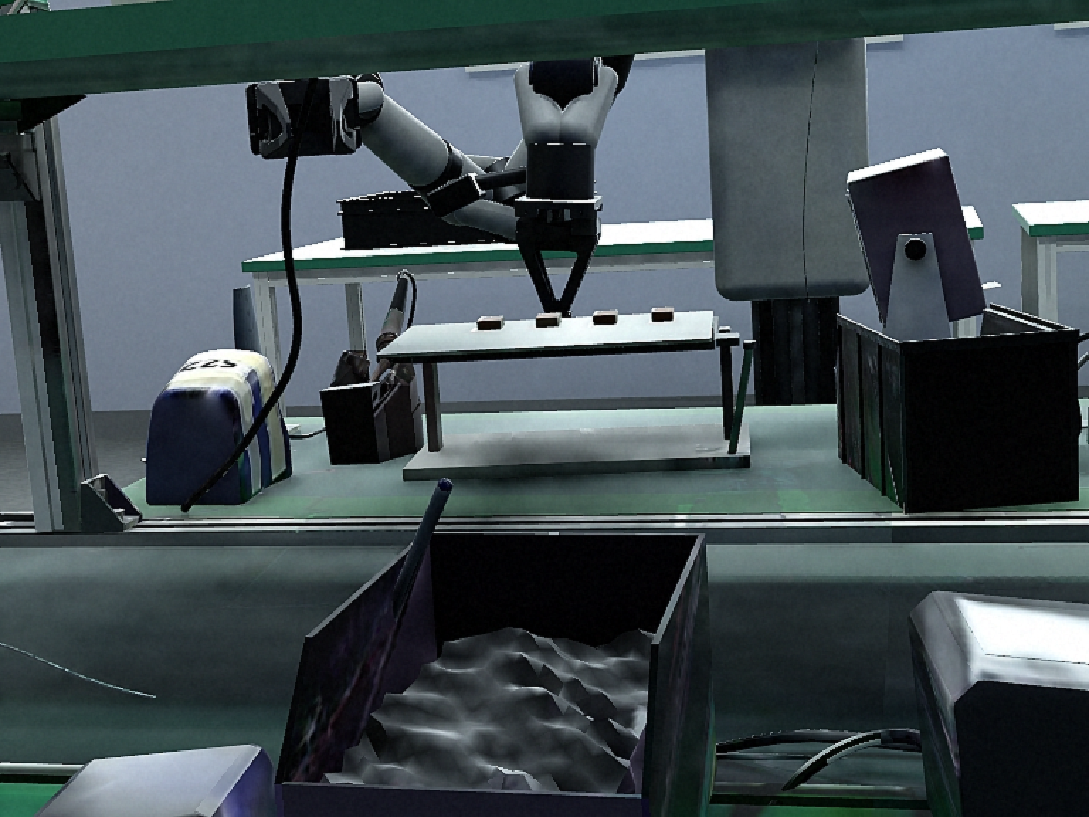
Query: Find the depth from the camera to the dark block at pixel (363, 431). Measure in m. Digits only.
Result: 1.49
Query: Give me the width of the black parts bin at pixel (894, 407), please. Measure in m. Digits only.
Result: 0.12
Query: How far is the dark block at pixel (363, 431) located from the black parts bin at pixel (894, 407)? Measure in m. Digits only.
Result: 0.50
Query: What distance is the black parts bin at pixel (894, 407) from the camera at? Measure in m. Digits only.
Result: 1.20
